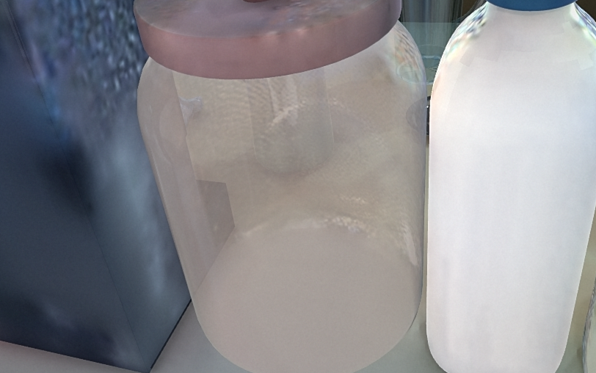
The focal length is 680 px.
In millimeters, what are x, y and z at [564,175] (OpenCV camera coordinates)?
(110, -4, 285)

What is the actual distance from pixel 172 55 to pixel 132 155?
0.097 metres

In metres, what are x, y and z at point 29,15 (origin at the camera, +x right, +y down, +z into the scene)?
(-0.113, -0.072, 0.284)

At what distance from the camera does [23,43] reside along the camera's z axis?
0.925 ft

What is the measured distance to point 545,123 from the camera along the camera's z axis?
272mm

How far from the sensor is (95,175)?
33.9 cm

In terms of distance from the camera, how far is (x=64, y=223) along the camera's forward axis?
0.346m

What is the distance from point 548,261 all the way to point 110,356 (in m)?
0.261

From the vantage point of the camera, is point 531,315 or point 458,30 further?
point 531,315

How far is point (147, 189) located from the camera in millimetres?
389

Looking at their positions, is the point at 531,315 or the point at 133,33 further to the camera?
the point at 133,33

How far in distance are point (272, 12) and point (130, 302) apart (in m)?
0.189

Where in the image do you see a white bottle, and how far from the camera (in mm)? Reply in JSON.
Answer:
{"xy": [553, 112], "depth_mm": 270}

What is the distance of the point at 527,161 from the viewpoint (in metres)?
0.283

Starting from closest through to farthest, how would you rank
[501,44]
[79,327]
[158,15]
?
1. [501,44]
2. [158,15]
3. [79,327]

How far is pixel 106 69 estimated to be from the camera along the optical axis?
1.112 ft

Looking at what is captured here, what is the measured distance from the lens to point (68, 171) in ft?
1.052
